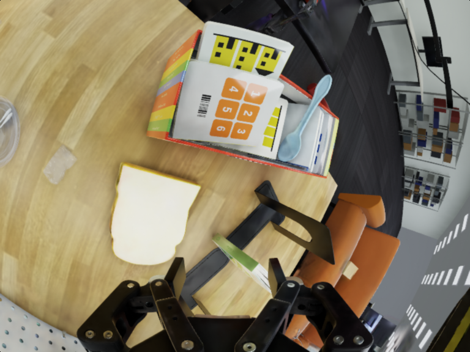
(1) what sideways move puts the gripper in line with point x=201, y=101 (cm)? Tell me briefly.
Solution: It comes to 2.6 centimetres left.
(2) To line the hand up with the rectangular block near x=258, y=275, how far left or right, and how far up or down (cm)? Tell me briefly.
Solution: Shift it 3.8 centimetres right and 6.5 centimetres down.
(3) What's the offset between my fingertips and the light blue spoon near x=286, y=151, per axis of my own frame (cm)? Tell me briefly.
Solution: Head 8.0 centimetres right, 9.8 centimetres up and 12.9 centimetres forward.
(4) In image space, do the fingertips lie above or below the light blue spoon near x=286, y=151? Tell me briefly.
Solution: In the 2D image, the fingertips are below the light blue spoon near x=286, y=151.
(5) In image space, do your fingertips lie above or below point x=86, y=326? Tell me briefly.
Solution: The fingertips appear above point x=86, y=326 in the camera image.
